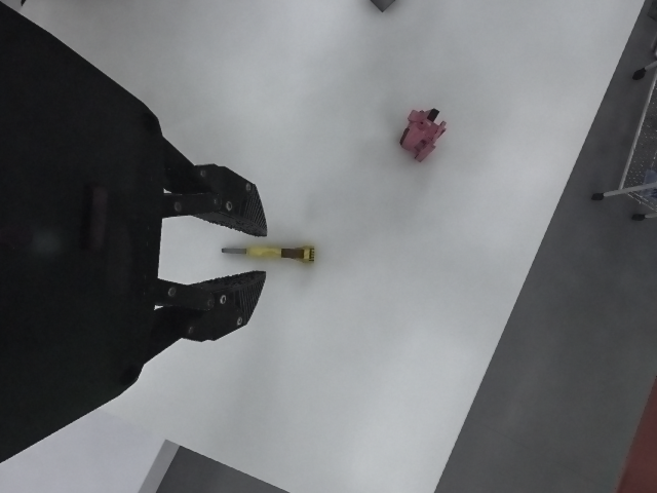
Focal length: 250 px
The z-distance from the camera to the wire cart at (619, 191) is 1093 millimeters.
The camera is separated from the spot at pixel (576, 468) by 1144 millimeters.
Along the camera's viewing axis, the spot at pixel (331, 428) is 255 millimeters out.
